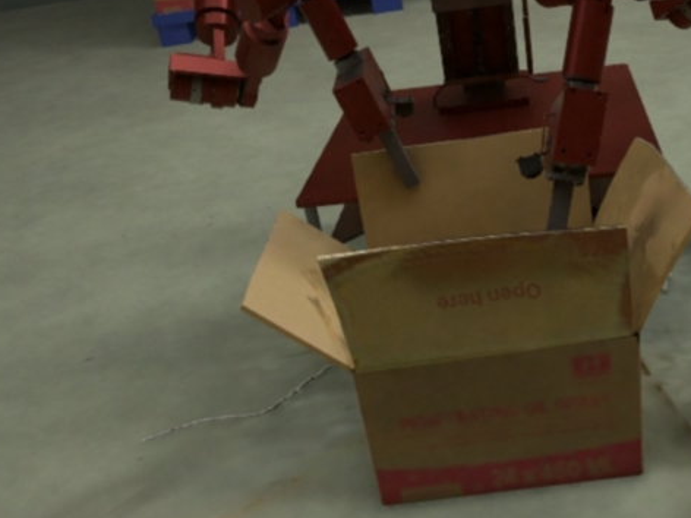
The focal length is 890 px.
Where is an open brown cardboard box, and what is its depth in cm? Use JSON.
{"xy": [502, 343], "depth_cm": 100.1}
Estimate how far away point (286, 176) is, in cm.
222.6
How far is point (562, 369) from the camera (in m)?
1.02
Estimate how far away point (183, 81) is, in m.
1.25
